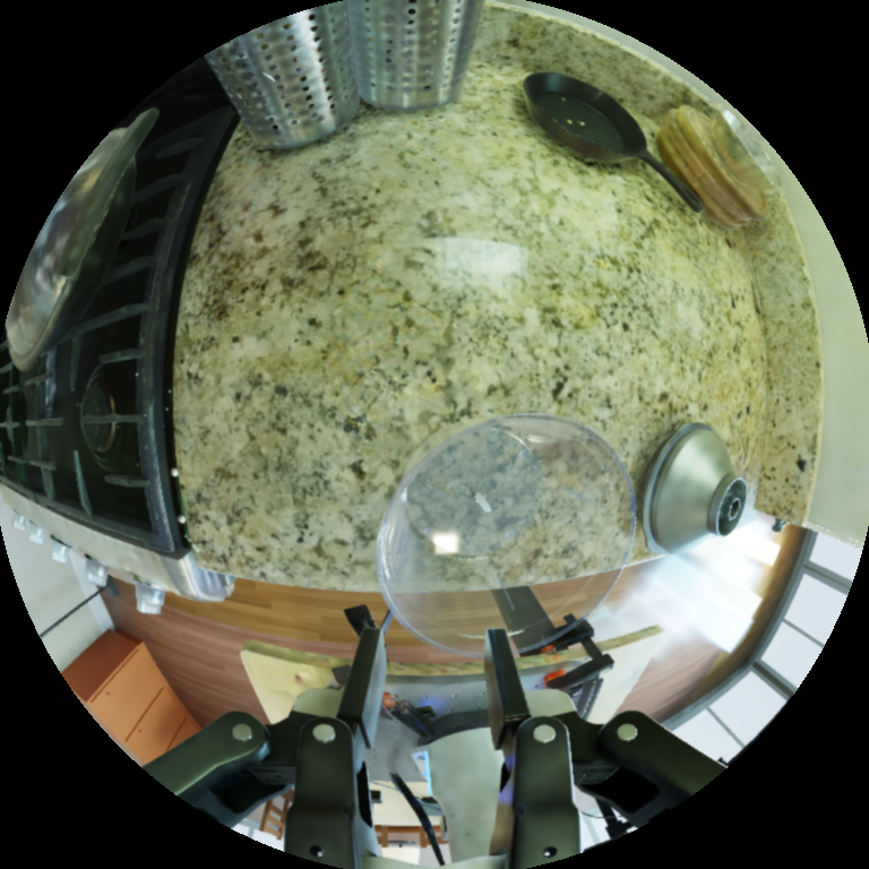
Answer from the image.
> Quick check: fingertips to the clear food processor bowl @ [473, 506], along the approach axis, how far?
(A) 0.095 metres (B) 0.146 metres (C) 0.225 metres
B
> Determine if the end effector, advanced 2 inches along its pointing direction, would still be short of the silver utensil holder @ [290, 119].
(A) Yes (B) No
A
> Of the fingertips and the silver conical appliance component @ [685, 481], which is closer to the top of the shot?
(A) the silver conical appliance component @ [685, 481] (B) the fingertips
A
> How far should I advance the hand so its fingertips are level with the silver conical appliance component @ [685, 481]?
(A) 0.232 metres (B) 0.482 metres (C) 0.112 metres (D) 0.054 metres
C
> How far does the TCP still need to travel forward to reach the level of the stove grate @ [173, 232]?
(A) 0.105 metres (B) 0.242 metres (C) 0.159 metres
A
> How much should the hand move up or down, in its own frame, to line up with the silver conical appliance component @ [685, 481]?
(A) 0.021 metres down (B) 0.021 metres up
B
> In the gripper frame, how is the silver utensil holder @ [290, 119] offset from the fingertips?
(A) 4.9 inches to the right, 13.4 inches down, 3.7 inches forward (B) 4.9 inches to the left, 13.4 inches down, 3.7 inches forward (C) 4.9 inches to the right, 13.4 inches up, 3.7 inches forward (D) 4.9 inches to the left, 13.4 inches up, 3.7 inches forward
D
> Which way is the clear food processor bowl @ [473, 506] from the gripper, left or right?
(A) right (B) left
A
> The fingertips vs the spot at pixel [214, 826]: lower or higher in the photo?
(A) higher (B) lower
A
